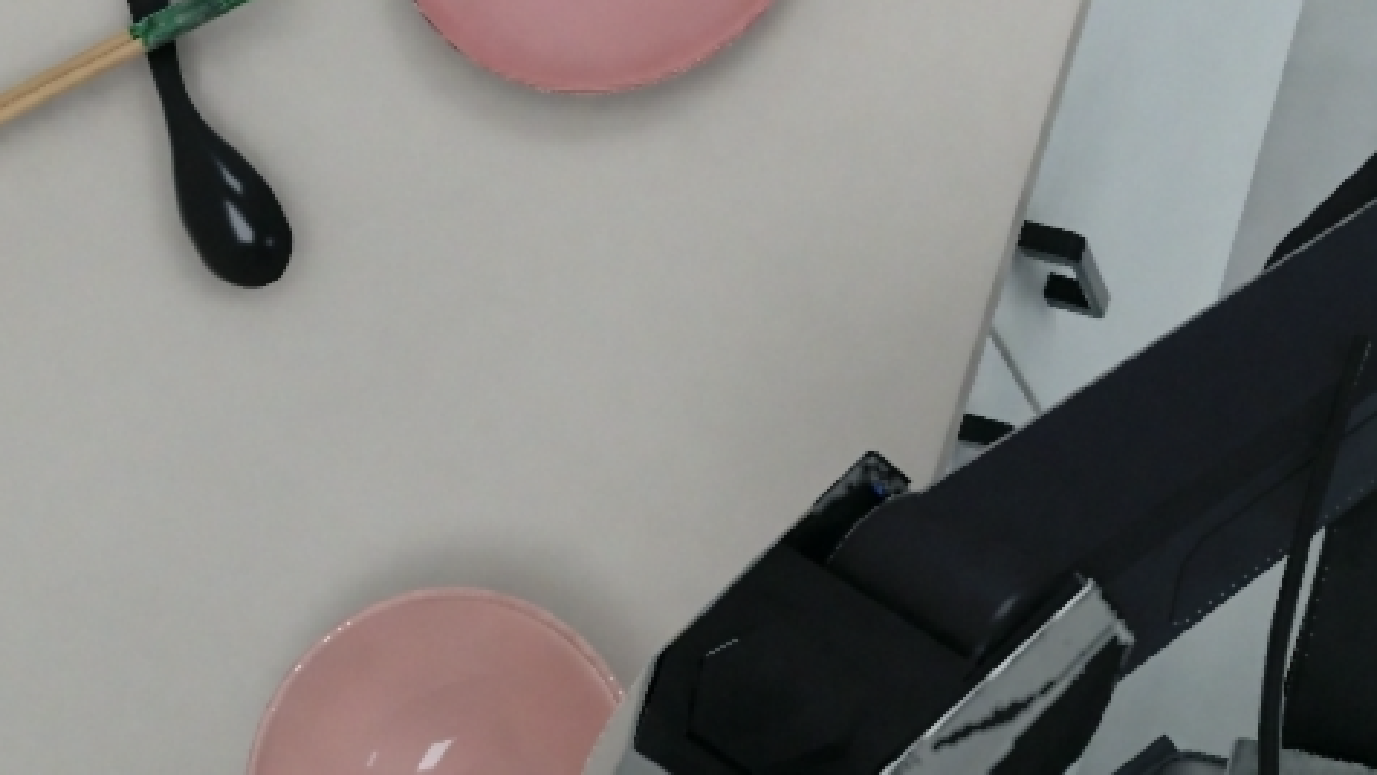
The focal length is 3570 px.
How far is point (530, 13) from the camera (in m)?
1.382
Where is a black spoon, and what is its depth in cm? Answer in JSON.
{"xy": [224, 206], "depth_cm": 137.2}
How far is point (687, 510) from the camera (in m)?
1.312
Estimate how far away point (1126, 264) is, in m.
1.660
